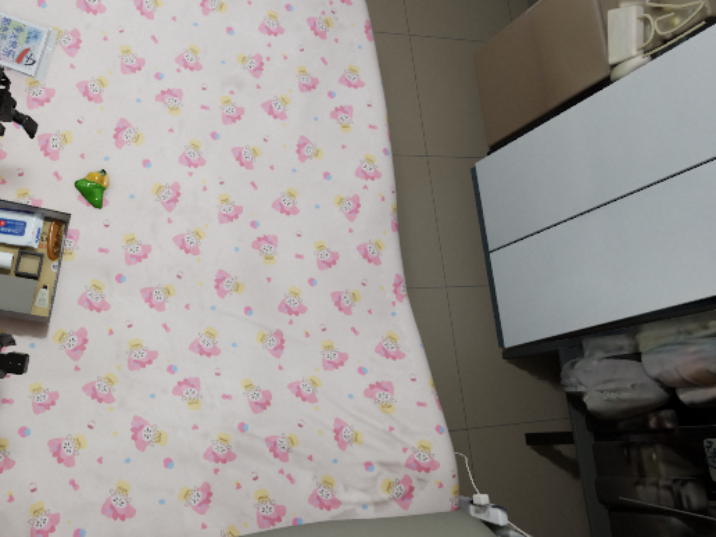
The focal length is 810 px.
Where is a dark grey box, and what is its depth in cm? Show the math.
Location: (52, 214)
Opposite edges: (3, 316), (26, 204)
Span in pixels = sqrt((26 - 3)^2 + (316 - 204)^2) = 114 px
Real span ≈ 31.9 cm
Distance = focal length * real span / span in pixels = 810 * 31.9 / 114 = 226.7 cm
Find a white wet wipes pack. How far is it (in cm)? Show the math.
Location: (28, 224)
Opposite edges: (9, 243), (14, 209)
Span in pixels = sqrt((14 - 9)^2 + (243 - 209)^2) = 34 px
Real span ≈ 9.8 cm
Distance = focal length * real span / span in pixels = 810 * 9.8 / 34 = 233.5 cm
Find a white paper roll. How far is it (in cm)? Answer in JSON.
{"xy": [2, 257], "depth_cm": 223.5}
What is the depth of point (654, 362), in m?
2.613
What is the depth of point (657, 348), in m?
2.613
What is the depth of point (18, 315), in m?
2.224
